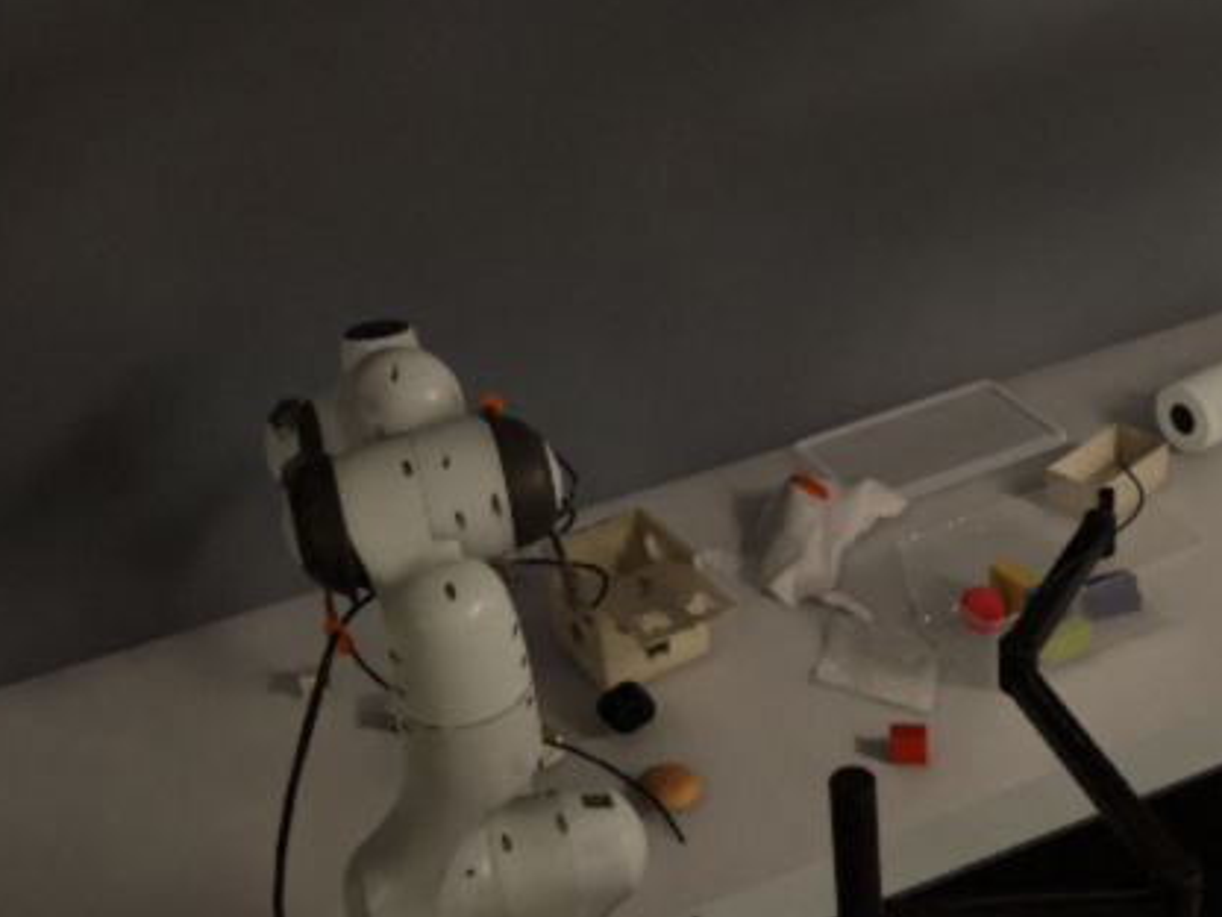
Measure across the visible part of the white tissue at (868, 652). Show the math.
True size ≈ 14.1 cm
Endpoints: (828, 639), (936, 675)
Apparent size = sqrt((936 - 828)^2 + (675 - 639)^2) = 114 px
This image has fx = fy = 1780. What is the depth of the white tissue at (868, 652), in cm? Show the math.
Distance from the camera = focal length * true size / apparent size = 1780 * 14.1 / 114 = 220.2 cm
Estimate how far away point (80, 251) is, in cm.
203.1
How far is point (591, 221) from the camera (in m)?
2.270
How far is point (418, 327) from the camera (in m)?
2.240
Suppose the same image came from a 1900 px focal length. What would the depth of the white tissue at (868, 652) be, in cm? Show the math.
Distance from the camera = focal length * true size / apparent size = 1900 * 14.1 / 114 = 235.0 cm
